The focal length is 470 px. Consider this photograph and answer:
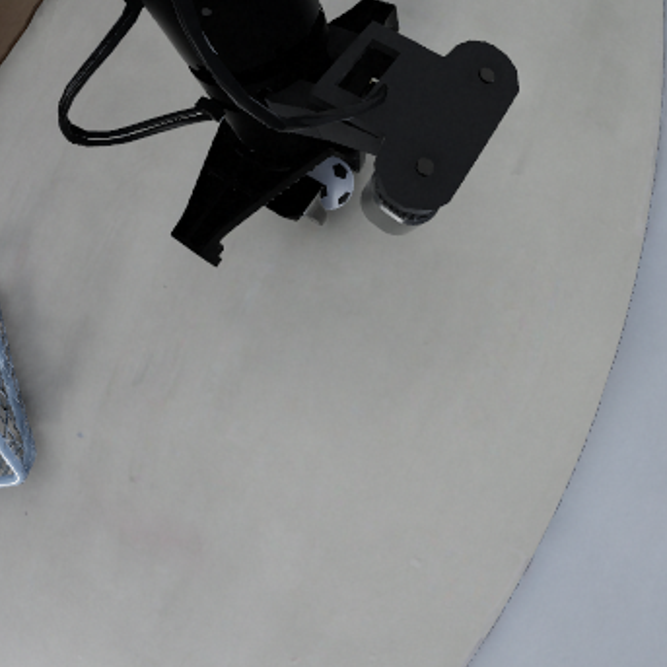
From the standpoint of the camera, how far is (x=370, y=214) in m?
0.160

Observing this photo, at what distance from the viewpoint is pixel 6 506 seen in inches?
11.28

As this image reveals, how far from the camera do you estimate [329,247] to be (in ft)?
0.971

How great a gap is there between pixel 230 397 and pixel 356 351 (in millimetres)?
87

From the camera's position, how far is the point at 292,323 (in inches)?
11.62

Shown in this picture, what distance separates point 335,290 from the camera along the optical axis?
0.296 metres

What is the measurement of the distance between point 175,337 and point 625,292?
325 mm

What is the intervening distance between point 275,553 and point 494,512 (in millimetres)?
154

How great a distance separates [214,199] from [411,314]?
0.499ft

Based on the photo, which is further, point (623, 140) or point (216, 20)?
point (623, 140)

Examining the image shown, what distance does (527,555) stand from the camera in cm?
30.1

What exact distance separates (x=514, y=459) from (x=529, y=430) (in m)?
0.023

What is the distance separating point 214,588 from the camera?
0.293 m

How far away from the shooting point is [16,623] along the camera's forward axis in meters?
0.286

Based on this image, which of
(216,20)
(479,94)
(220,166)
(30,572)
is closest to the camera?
(216,20)

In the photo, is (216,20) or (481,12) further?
(481,12)

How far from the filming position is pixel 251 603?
294 millimetres

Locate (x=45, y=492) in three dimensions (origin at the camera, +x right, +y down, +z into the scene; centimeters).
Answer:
(-21.2, 12.4, 28.8)

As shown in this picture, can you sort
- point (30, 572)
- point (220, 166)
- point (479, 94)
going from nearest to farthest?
point (479, 94) < point (220, 166) < point (30, 572)

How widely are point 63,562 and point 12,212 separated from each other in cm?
27.3

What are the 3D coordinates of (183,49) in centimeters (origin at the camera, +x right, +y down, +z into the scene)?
(-5.0, -9.4, 12.9)

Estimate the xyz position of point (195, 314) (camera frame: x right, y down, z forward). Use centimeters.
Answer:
(-8.9, -1.2, 29.3)

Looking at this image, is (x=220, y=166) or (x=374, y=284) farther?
(x=374, y=284)
